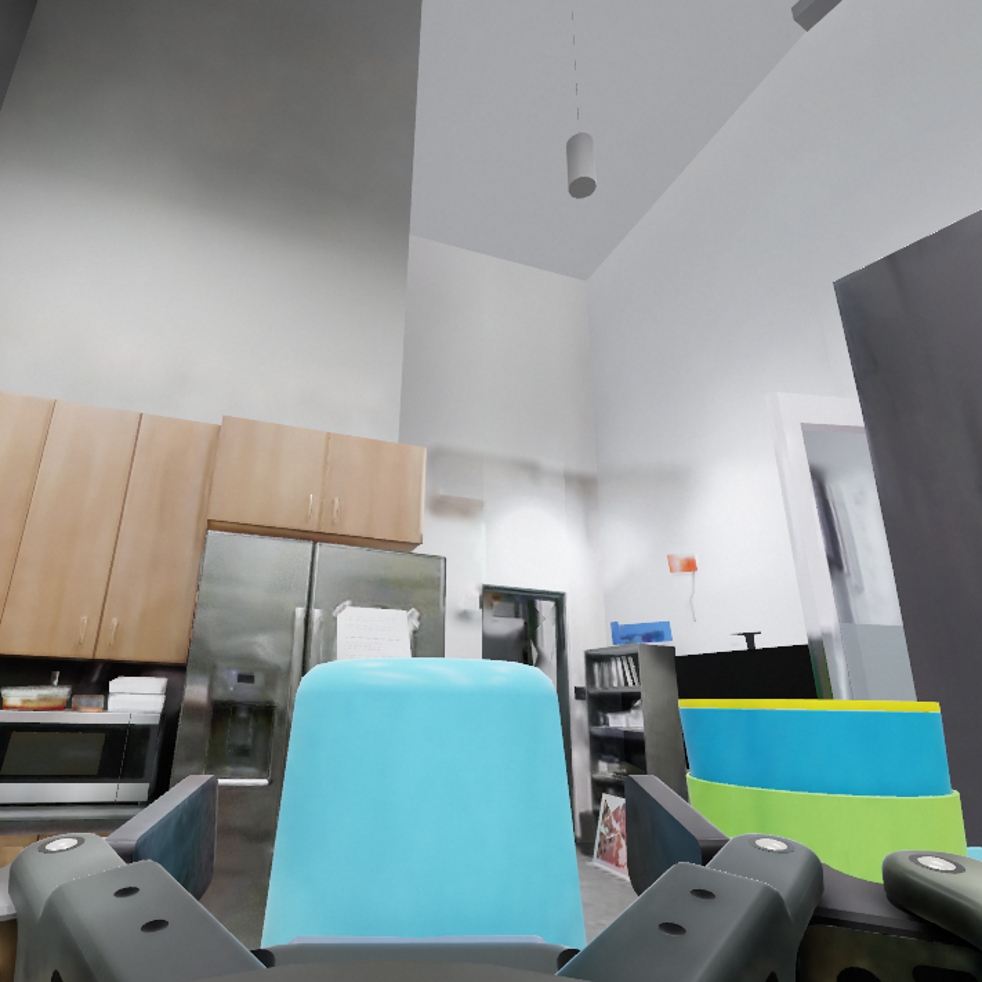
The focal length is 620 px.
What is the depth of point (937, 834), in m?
0.20
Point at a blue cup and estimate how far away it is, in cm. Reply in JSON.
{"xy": [862, 752], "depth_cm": 20.2}
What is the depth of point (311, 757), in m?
0.11
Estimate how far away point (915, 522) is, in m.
0.81
